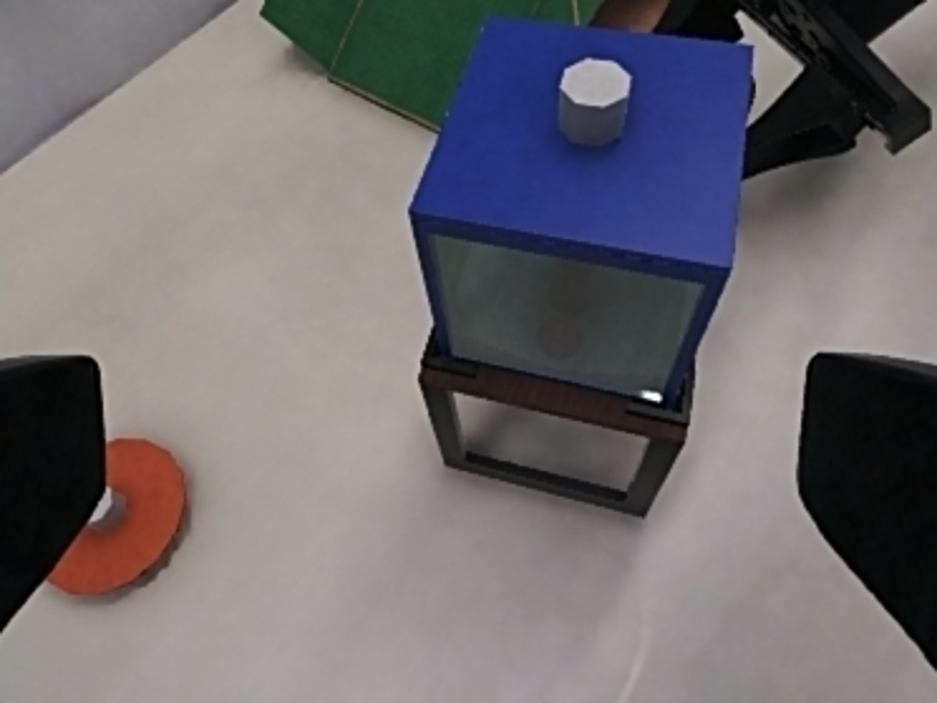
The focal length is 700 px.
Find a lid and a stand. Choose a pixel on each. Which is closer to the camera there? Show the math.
Lid: at (555, 160), depth ≈ 19.3 cm
Stand: at (638, 419), depth ≈ 24.0 cm
Compare the depths: 19.3 < 24.0
Answer: lid
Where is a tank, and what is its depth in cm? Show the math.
Position in the image: (615, 338)
Edge pixels: (426, 291), (699, 341)
Apparent span = √((699 − 426)² + (341 − 291)²) = 278 px
Real span ≈ 8.4 cm
Depth = focal length × real span / apparent span = 700 × 8.4 / 278 = 21.2 cm
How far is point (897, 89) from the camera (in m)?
0.31
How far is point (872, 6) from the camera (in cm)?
32.5
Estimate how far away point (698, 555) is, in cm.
30.8
